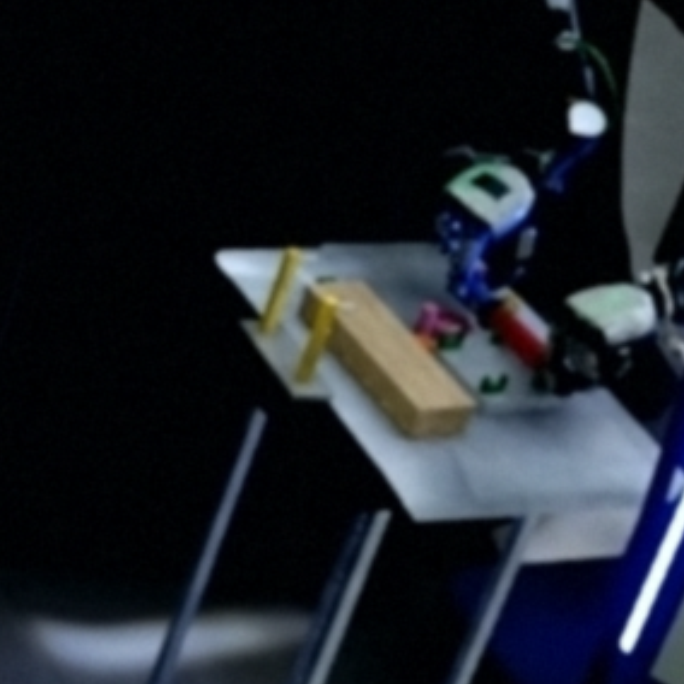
[request] Can you tell if the spot at pixel (352,425) is more than 2 meters away from the camera? (Y/N)
[reply] Y
[request] Work out how far the spot at pixel (610,319) is from the camera's viewpoint. Round it.
[reply] Depth: 3.5 meters.
[request] depth from camera for the spot at pixel (328,379)
Round it.
[reply] The camera is 3.5 meters from the spot at pixel (328,379).
[request] How far does the camera sit from the spot at pixel (584,456)? Round it.
[reply] 3.5 meters, roughly.
[request] Camera distance of the spot at pixel (514,429)? Round it.
[reply] 3.5 meters from the camera.
[request] What is the distance between the camera and the spot at pixel (538,427)? Round it.
[reply] Roughly 3.6 meters from the viewpoint.
[request] How far is the spot at pixel (598,352) from where the picture was taken? Round it.
[reply] 3.5 meters.
